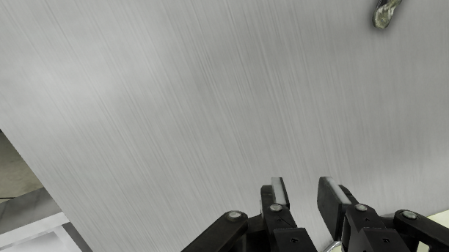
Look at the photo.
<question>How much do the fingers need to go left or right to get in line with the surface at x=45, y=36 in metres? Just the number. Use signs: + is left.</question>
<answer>0.227</answer>
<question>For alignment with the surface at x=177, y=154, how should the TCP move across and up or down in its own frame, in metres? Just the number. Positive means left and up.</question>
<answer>[0.116, -0.029]</answer>
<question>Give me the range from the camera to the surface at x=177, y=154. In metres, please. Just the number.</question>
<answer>0.322</answer>
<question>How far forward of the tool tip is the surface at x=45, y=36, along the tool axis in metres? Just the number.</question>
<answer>0.137</answer>
